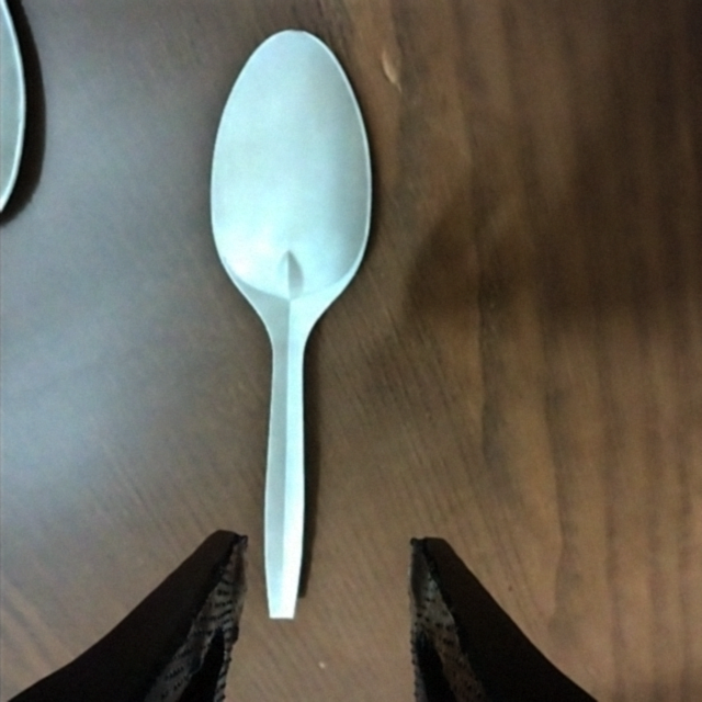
Question: Along the viewing direction, how far away is the white spoon at pixel (275, 144)?
A: 10.6 cm B: 7.1 cm C: 3.2 cm D: 4.7 cm
Answer: A

Question: Along the viewing direction, how far away is pixel (600, 32)?
A: 11.1 cm B: 6.2 cm
Answer: A

Question: Along the viewing direction, how far away is pixel (363, 226)?
A: 11.9 cm B: 22.7 cm
Answer: A

Question: Along the viewing direction, how far away is pixel (501, 449)?
A: 15.3 cm B: 63.7 cm C: 31.2 cm
Answer: A

Question: Along the viewing direction, how far away is pixel (31, 485)?
A: 15.2 cm B: 26.7 cm
Answer: A

Question: Along the viewing direction, how far away is pixel (1, 227)?
A: 12.2 cm B: 6.6 cm
Answer: A

